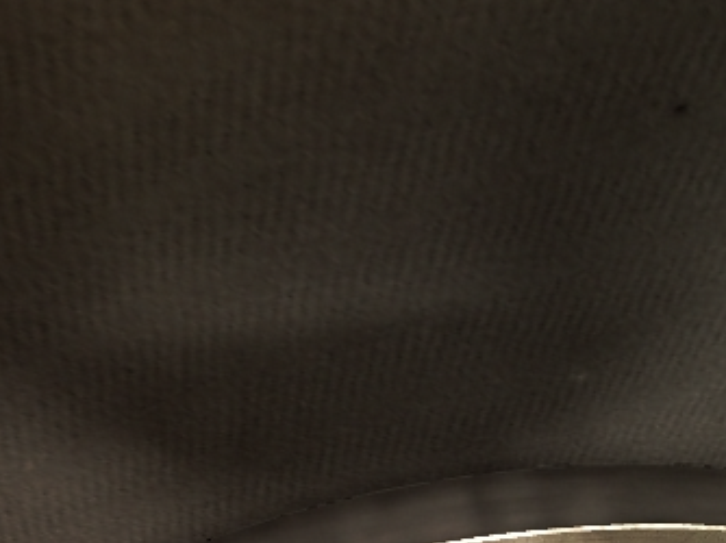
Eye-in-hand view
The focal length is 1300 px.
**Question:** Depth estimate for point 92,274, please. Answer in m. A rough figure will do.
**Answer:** 0.11 metres.

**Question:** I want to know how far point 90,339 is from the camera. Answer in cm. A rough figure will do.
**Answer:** 11 centimetres.

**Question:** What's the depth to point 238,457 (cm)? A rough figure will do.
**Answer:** 13 centimetres.

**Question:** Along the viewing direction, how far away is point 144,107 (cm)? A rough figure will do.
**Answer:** 9 centimetres.

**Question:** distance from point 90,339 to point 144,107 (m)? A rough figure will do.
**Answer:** 0.03 metres.

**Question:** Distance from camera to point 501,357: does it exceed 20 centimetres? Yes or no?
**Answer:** No.

